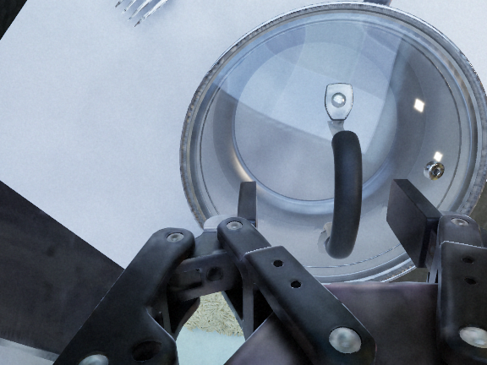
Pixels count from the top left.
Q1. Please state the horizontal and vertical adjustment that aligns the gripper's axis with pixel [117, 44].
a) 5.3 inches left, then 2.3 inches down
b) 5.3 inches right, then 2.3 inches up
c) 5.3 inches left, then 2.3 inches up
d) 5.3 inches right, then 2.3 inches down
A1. c

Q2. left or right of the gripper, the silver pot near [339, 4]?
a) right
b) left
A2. a

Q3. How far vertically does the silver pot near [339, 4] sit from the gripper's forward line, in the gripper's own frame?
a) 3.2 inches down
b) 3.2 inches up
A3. b

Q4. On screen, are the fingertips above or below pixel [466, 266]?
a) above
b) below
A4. a

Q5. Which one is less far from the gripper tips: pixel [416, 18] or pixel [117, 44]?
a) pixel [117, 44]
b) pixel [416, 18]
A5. b

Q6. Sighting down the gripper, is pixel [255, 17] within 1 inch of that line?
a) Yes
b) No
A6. b

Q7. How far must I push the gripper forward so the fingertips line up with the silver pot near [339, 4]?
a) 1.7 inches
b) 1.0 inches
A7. a

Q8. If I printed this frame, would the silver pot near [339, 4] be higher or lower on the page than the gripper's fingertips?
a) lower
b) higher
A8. b

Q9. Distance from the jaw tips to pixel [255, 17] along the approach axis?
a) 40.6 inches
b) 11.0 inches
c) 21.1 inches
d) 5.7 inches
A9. d

